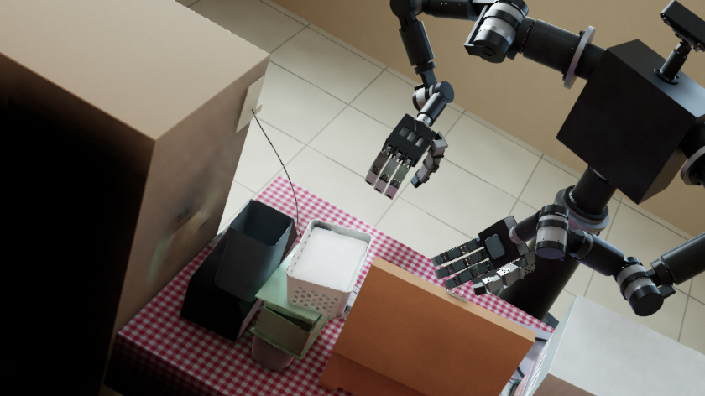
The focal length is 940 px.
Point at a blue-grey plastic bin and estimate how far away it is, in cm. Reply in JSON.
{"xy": [263, 229], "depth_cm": 203.4}
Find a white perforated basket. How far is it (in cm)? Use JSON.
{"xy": [294, 288], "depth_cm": 192.1}
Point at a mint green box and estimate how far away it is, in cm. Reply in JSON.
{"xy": [286, 329], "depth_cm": 196.7}
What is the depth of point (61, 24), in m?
1.77
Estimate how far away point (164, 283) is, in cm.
212.1
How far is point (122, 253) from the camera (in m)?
1.83
